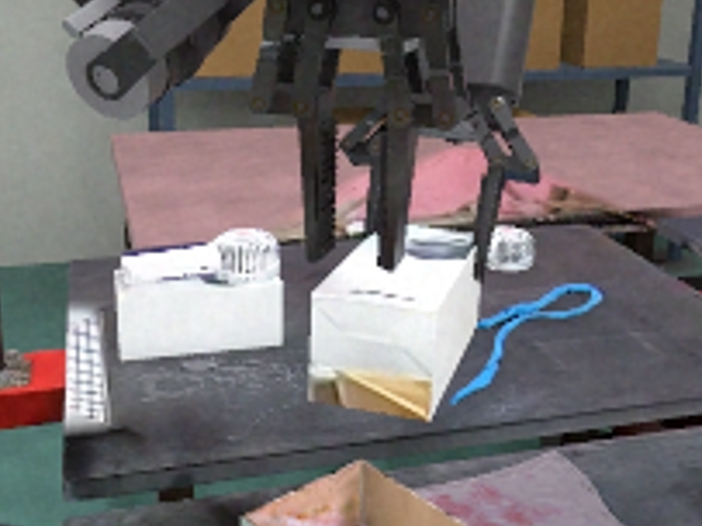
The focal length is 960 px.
Question: Which one is closer up, the spot at [243, 375] or the spot at [617, 306]? Use a full sentence.
Answer: In this photo, of the spot at [243, 375] and the spot at [617, 306], the one closer to the camera is the spot at [243, 375].

Question: Can you tell how far the handheld fan at [261, 250] is from the camera? Use a full sentence.
Answer: The handheld fan at [261, 250] is at a depth of 85.8 cm.

Question: What's the distance to the white fan box at [254, 316] from the camera position? Use a full sentence.
Answer: The range from the camera to the white fan box at [254, 316] is 86.8 cm.

Question: Is it the spot at [662, 230] or the spot at [506, 247] that's farther from the camera? Use a full sentence.
Answer: Of the spot at [662, 230] and the spot at [506, 247], the camera is farther from the spot at [662, 230].

Question: How distant is the handheld fan at [261, 250] from the white fan box at [254, 316]? Use a full sentence.
Answer: The vector from the white fan box at [254, 316] to the handheld fan at [261, 250] has a length of 6.0 cm.

Question: Given the spot at [551, 240] and the spot at [316, 410], return the one closer to the camera. Use a full sentence.
Answer: Comparing how far the spot at [551, 240] and the spot at [316, 410] are from the camera, the nearer is the spot at [316, 410].

Question: Range to the spot at [534, 288]? Use a full sentence.
Answer: The spot at [534, 288] sits 102.9 cm from the camera.

